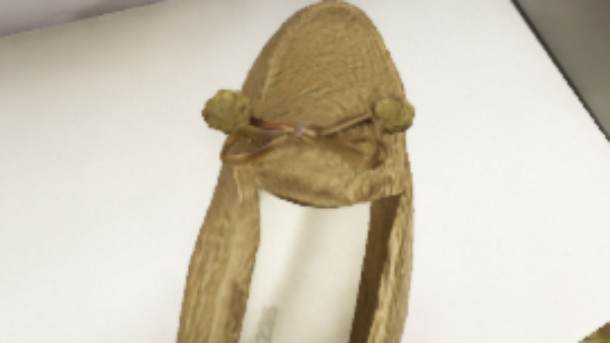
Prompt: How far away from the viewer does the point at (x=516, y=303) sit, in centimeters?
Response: 22.3 centimeters.

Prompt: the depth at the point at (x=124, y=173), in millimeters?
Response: 268 millimeters.

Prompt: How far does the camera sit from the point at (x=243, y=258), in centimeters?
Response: 17.8 centimeters.

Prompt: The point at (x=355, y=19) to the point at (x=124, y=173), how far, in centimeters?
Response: 15.2 centimeters.

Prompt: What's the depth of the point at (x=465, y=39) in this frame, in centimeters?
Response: 28.6 centimeters.

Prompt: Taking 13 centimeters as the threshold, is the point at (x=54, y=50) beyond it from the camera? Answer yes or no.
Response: Yes.

